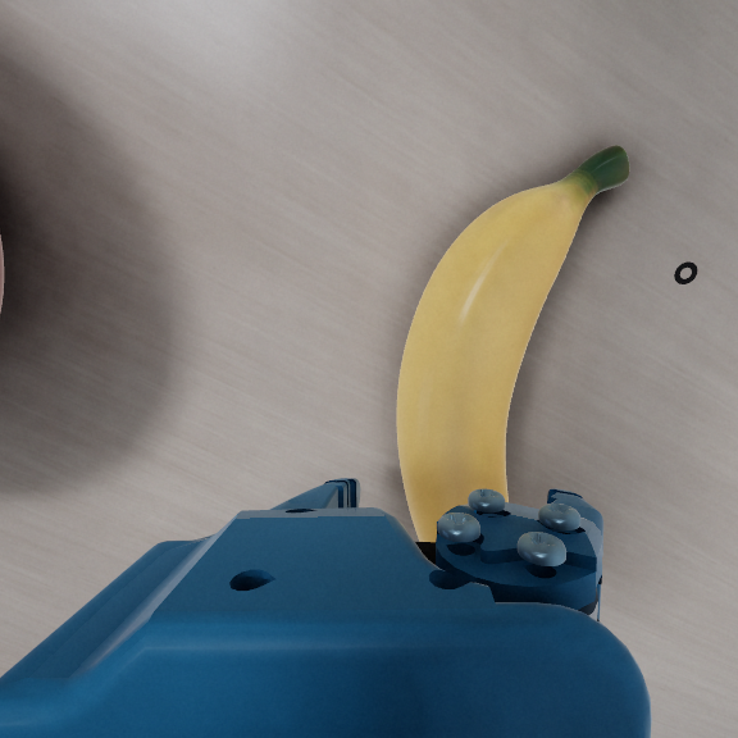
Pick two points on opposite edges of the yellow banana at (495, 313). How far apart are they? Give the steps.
Actual span ≈ 10.8 cm
Opposite edges: (416, 530), (543, 185)
Apparent span = √((543 - 416)² + (530 - 185)²) = 368 px
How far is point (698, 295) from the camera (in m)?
0.145
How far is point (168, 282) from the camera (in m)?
0.144
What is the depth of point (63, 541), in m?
0.185
